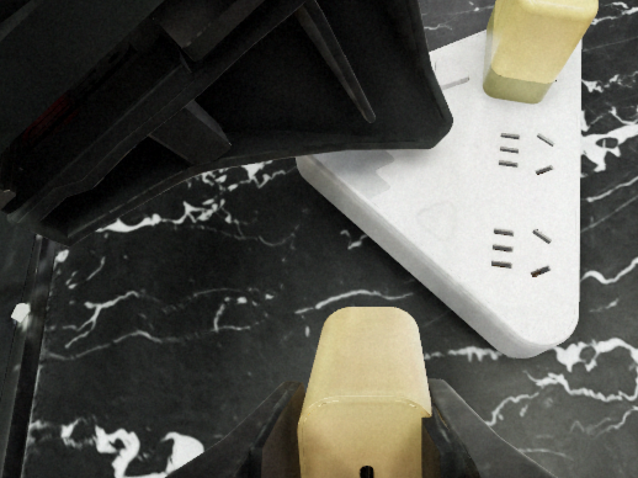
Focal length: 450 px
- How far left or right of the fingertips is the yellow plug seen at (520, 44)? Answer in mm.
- Right: 51mm
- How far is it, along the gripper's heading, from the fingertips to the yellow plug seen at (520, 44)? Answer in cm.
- About 10.5cm
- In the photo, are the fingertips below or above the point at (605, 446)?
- Above
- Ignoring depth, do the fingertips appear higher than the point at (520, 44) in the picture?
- No
